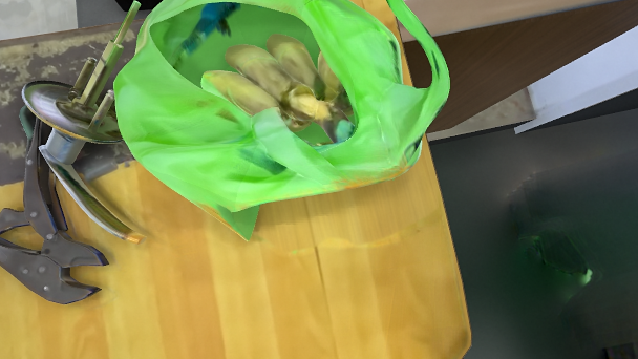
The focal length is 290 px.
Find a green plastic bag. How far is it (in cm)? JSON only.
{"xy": [387, 117], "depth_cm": 23.4}
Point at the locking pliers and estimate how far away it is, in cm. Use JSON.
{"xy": [54, 284], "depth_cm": 24.3}
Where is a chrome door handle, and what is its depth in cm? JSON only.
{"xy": [48, 100], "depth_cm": 22.5}
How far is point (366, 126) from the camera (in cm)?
23.3
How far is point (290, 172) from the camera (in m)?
0.215
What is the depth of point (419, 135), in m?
0.233
